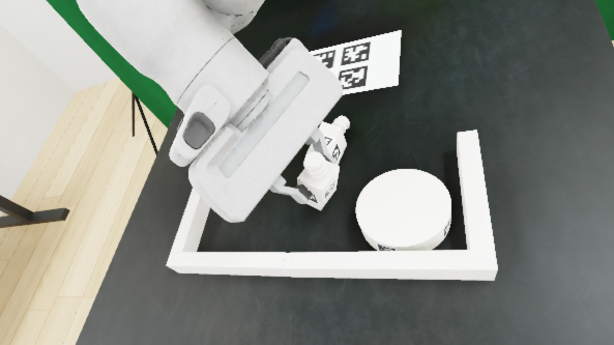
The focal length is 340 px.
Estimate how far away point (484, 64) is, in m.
0.458
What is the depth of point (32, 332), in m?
1.625
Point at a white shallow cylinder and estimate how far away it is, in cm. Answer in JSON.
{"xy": [386, 207], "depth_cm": 37.3}
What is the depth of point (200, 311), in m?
0.436
